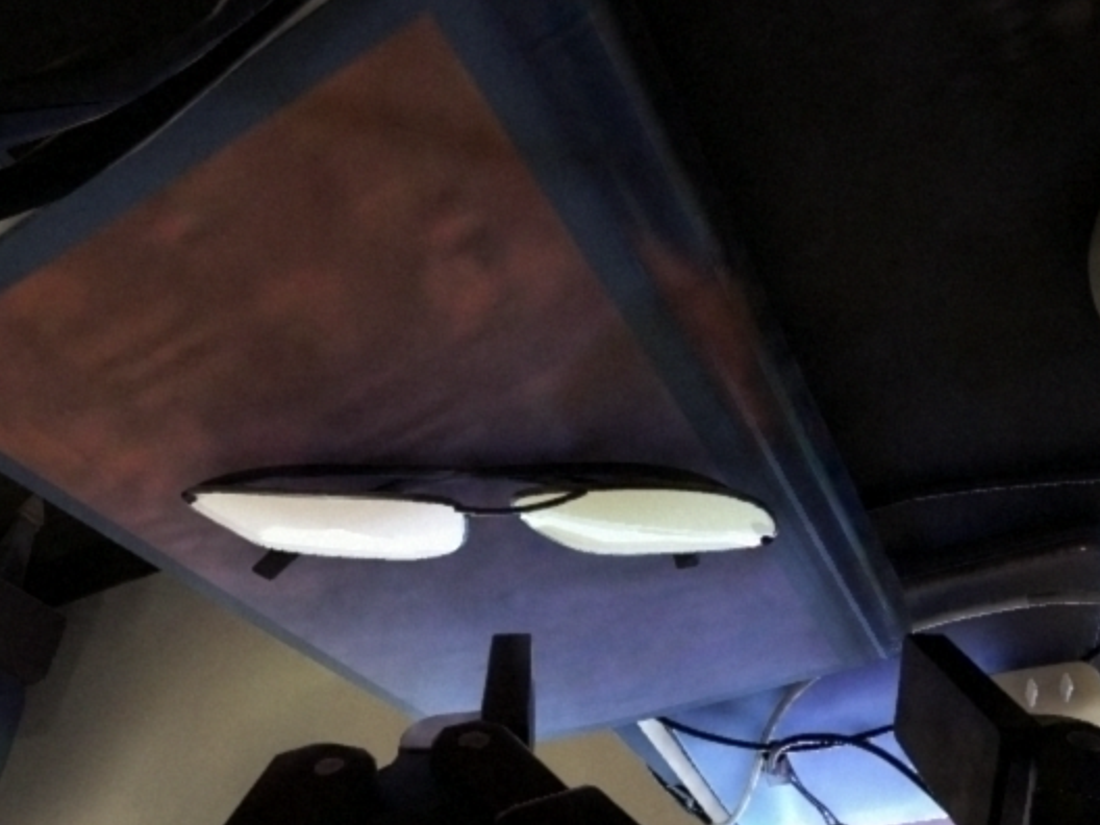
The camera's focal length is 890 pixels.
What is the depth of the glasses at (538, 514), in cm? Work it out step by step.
Physical size ≈ 12.3 cm
Opposite edges: (216, 524), (770, 507)
Apparent size = √((770 - 216)² + (524 - 507)²) = 554 px
Depth = focal length × physical size / apparent size = 890 × 12.3 / 554 = 19.8 cm
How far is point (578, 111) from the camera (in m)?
0.138
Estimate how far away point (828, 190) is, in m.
0.205
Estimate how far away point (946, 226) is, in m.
0.213
